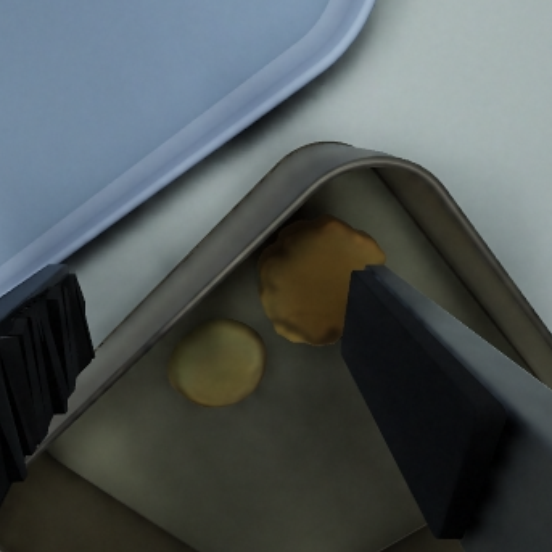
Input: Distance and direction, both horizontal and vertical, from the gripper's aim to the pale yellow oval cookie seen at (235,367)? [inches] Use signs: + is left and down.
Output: (-0.2, 2.0)
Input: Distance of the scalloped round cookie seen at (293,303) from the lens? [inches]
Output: 5.9
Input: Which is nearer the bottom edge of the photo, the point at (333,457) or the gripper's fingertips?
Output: the point at (333,457)
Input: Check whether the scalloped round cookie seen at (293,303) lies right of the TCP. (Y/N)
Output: Y
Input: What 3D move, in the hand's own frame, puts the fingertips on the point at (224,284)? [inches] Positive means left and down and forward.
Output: (-0.1, 0.7, 2.8)
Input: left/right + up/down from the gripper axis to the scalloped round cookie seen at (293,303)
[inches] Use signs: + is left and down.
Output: (-1.0, 0.8)
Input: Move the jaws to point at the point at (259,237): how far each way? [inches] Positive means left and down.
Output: (-0.4, -0.4)
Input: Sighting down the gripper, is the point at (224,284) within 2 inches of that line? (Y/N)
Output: Y
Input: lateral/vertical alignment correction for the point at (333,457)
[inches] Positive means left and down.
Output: (-2.1, 4.1)
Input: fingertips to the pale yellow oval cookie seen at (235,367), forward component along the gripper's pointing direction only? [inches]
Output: 2.5
